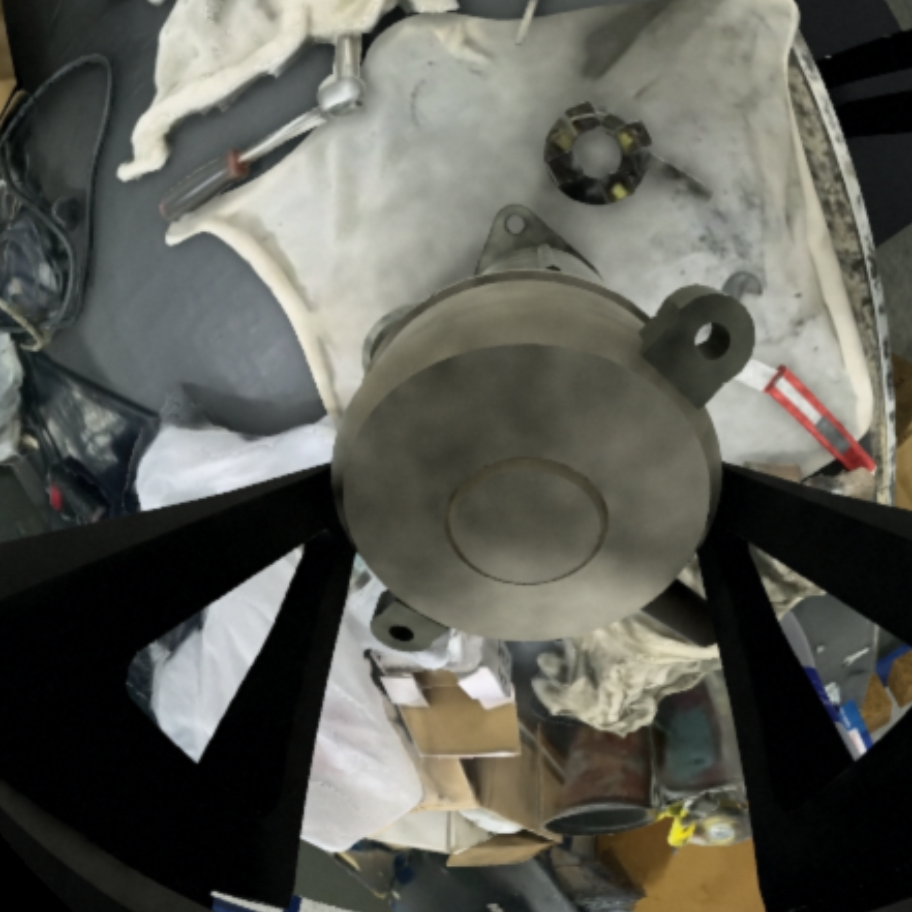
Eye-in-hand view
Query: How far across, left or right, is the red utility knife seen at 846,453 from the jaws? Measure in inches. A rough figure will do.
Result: 9 to the right
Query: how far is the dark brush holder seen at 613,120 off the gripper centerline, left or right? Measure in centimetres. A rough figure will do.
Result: 4 to the right
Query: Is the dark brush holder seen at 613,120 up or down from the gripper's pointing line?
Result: up
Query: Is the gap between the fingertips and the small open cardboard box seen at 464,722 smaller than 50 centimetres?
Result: yes
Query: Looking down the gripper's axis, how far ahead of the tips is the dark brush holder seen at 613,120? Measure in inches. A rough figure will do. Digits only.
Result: 7
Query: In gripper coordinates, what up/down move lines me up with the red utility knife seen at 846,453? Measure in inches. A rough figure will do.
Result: 4 down
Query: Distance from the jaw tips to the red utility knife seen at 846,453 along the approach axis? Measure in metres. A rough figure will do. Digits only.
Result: 0.17
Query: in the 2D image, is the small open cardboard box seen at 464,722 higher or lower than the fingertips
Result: lower
